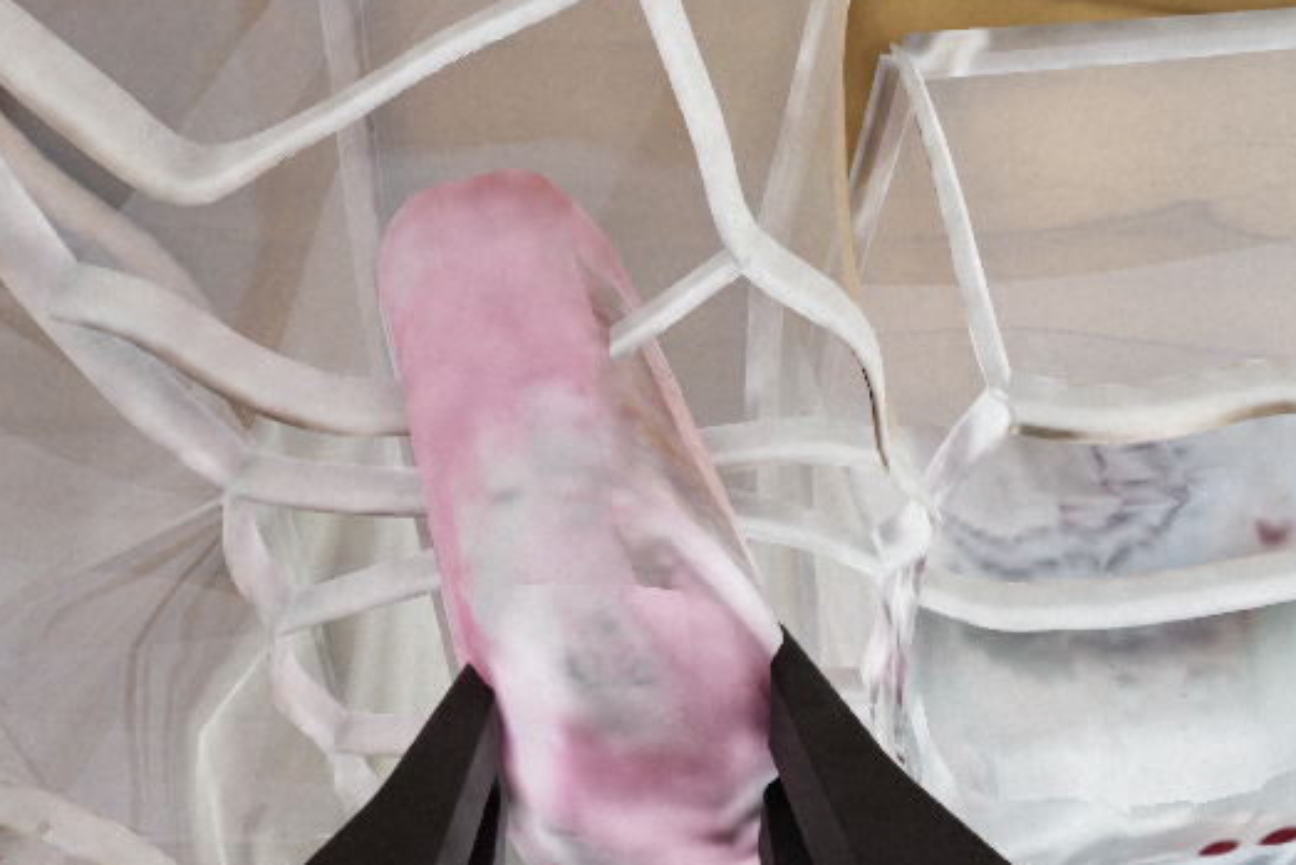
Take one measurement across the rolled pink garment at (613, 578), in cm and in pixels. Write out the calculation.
Actual size ≈ 3.9 cm
Opposite edges: (448, 626), (745, 540)
Size in pixels = √((745 − 448)² + (626 − 540)²) = 309 px
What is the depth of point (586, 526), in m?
0.110
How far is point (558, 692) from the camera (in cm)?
10.8
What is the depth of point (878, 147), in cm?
19.2
